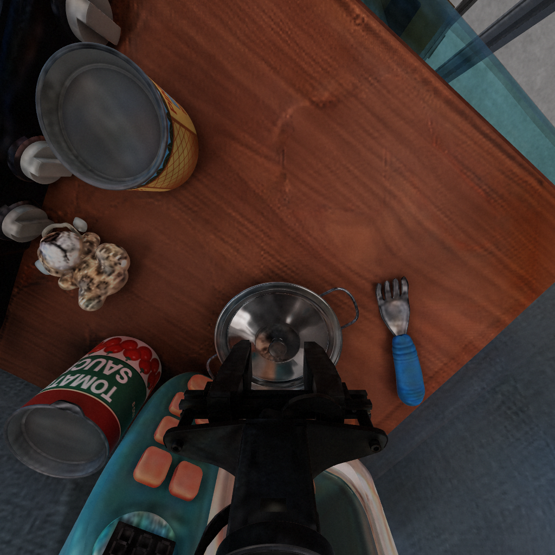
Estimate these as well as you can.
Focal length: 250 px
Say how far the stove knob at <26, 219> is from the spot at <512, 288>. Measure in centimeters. about 38.6 cm
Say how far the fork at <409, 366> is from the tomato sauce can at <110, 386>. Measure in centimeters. about 24.1 cm
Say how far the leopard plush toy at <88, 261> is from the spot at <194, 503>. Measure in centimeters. about 17.4 cm
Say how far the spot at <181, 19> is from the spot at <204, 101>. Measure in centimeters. about 4.6 cm
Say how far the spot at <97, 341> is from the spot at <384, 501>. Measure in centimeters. about 38.6 cm
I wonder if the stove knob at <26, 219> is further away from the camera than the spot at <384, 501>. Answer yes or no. no
